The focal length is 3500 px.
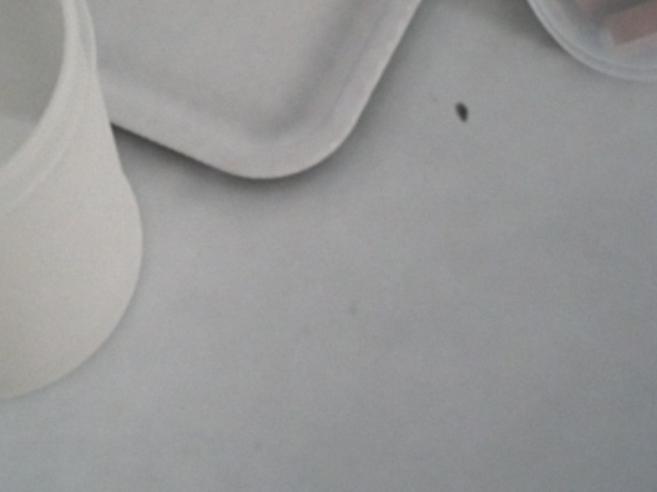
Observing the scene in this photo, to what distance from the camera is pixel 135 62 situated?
3.316 feet

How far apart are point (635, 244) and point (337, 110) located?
92 mm

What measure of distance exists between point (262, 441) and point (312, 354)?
1.13 inches

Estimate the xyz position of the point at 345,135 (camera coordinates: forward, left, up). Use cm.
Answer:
(98.5, -0.5, 3.1)

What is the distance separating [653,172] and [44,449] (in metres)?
0.188

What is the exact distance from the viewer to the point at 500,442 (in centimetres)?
96.1

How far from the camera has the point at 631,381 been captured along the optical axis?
3.163ft

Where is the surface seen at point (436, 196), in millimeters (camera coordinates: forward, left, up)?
(990, -31, 14)

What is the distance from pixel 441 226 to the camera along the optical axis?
98.6 cm

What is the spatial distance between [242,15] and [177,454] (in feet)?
0.438

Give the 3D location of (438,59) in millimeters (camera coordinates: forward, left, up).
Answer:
(1006, -32, 54)

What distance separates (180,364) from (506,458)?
0.096m

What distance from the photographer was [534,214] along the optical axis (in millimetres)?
985

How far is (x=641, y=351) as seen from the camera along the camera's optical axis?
967mm

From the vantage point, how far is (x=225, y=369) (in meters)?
0.976

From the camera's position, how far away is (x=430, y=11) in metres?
1.011

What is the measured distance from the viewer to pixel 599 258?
979 mm

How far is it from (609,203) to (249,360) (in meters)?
0.110
